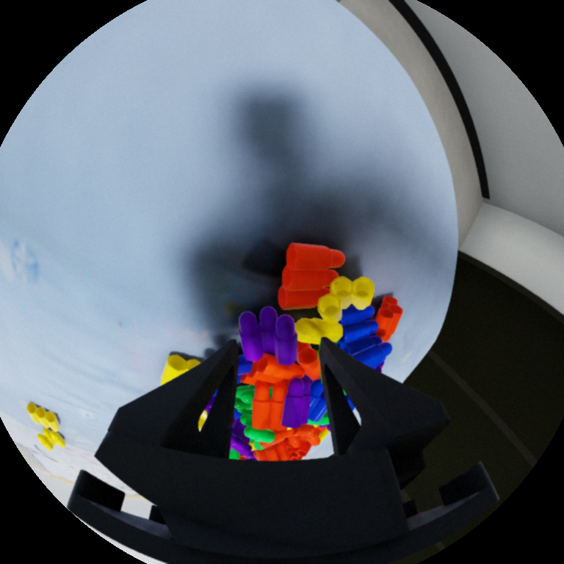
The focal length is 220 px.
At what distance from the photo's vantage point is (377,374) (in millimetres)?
64

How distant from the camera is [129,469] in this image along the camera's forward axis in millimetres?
26

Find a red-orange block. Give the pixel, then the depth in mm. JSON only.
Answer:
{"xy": [301, 260], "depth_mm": 118}

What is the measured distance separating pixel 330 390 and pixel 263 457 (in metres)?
0.209

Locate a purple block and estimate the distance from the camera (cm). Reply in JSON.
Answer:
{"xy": [258, 338], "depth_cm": 13.8}

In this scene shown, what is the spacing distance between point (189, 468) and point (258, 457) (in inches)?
10.19

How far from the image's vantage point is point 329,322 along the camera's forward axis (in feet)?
0.481

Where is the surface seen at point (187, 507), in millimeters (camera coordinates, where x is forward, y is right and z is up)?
(23, -19, -46)

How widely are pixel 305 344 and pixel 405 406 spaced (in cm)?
13.2

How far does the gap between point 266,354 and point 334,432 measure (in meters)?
0.076

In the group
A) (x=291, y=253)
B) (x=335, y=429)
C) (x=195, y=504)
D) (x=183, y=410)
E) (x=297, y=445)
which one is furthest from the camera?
(x=297, y=445)

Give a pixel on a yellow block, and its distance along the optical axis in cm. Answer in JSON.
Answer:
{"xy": [344, 299], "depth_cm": 13.3}

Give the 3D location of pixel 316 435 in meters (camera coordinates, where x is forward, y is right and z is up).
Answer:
(0.235, 0.046, -0.205)

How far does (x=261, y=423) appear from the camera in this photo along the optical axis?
14.0 cm

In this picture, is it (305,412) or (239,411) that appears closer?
(305,412)

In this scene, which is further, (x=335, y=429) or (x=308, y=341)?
(x=308, y=341)

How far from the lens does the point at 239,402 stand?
169 mm

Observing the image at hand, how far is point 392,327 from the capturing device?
17.4cm

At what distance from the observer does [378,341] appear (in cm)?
16.2

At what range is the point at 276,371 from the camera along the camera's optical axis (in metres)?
0.141
